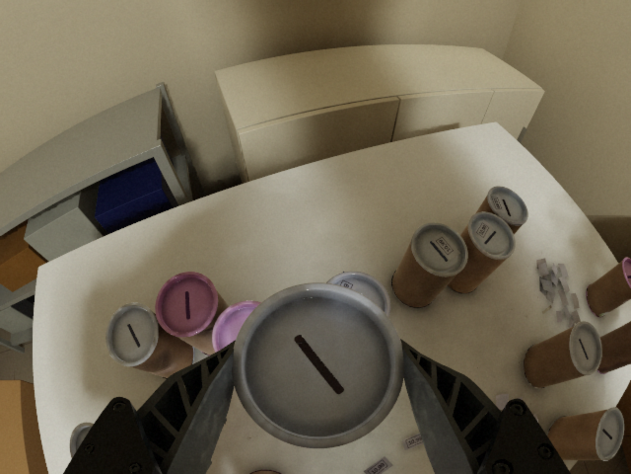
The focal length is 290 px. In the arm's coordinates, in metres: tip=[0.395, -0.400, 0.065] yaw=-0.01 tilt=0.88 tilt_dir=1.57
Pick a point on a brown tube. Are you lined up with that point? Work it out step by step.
Brown tube: pixel (574, 429)
Where the gripper would land if lowered straight down: (317, 373)
Offset right in the image ≈ 0.341 m
Offset up in the image ≈ -0.122 m
Image right, in the arm's axes = (cos(yaw), sin(yaw)) = (cos(-0.01), sin(-0.01)) = (1.000, -0.010)
Image up, in the arm's axes = (-sin(yaw), cos(yaw)) = (0.010, 1.000)
Move = offset right × image right + offset up × image up = 0.341 × (1.000, -0.010) + (-0.122) × (0.010, 1.000) = (0.340, -0.125) m
Target = tip + move = (0.395, -0.400) + (0.340, -0.125) = (0.735, -0.525) m
Distance to move = √(0.340² + (-0.125)²) = 0.362 m
Lined up (within 0.02 m)? 0.362 ≥ 0.02, so no
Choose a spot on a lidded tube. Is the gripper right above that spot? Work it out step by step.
Lidded tube: pixel (414, 286)
Where the gripper would land if lowered straight down: (317, 373)
Offset right in the image ≈ 0.119 m
Offset up in the image ≈ 0.110 m
Image right, in the arm's axes = (cos(yaw), sin(yaw)) = (cos(-0.01), sin(-0.01)) = (1.000, -0.010)
Image up, in the arm's axes = (-sin(yaw), cos(yaw)) = (0.010, 1.000)
Move = offset right × image right + offset up × image up = 0.119 × (1.000, -0.010) + 0.110 × (0.010, 1.000) = (0.120, 0.109) m
Target = tip + move = (0.395, -0.400) + (0.120, 0.109) = (0.515, -0.291) m
Distance to move = √(0.120² + 0.109²) = 0.162 m
Lined up (within 0.02 m)? 0.162 ≥ 0.02, so no
